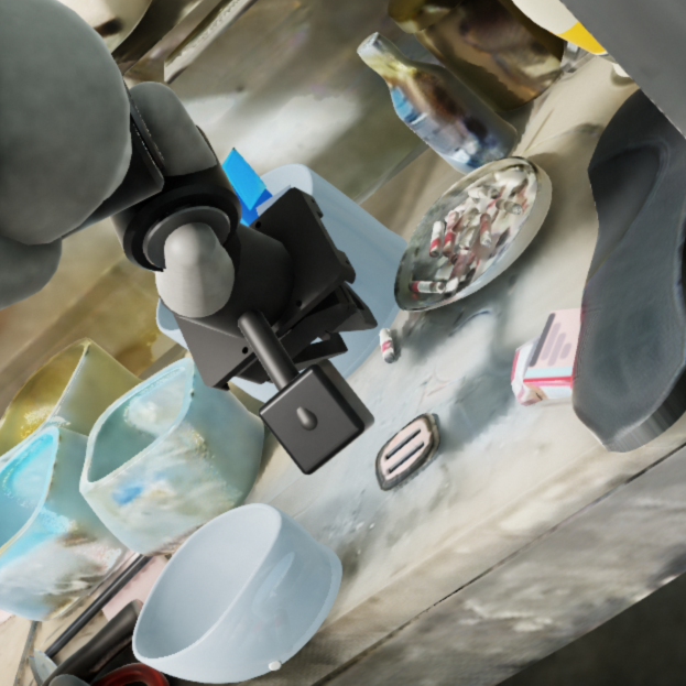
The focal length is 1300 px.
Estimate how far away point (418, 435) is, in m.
0.711
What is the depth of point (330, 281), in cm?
66.7
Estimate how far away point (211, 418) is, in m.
0.806
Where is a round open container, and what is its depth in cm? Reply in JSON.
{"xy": [282, 581], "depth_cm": 65.6}
